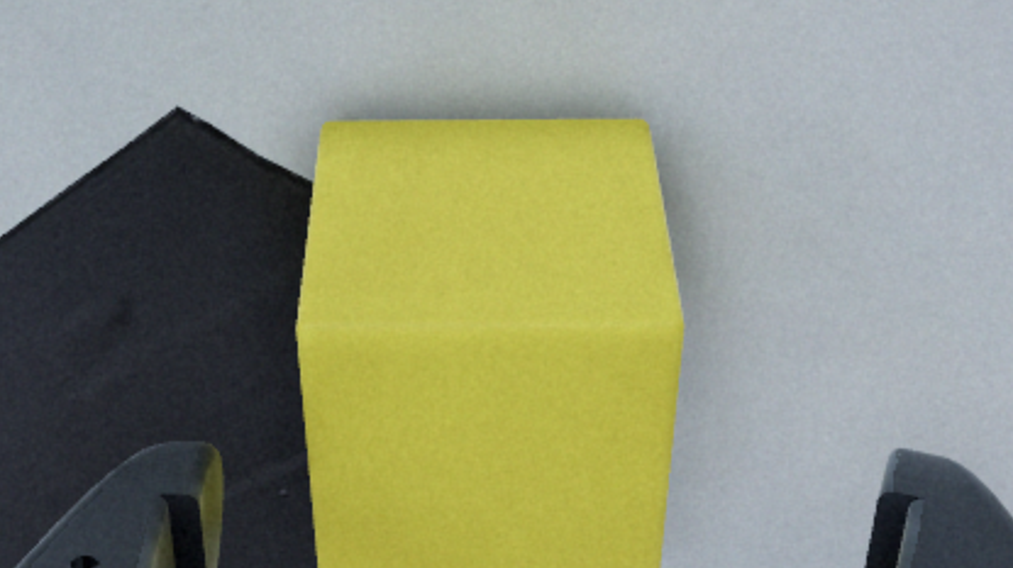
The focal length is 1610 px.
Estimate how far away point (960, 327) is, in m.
0.135
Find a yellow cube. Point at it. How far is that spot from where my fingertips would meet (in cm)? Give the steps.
Where the fingertips would meet: at (469, 467), depth ≈ 11.2 cm
Yellow cube: at (543, 440), depth ≈ 10.8 cm
Ahead = object depth − fingertip depth = 10.8 − 11.2 = -0.4 cm
Right of the fingertips ≈ 0.5 cm
Down from the fingertips ≈ -0.2 cm
Straight-line distance = √(ahead² + right² + down²) = √((-0.4)² + 0.5² + (-0.2)²) = 0.7 cm
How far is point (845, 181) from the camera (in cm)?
12.6
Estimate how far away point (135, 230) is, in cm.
12.8
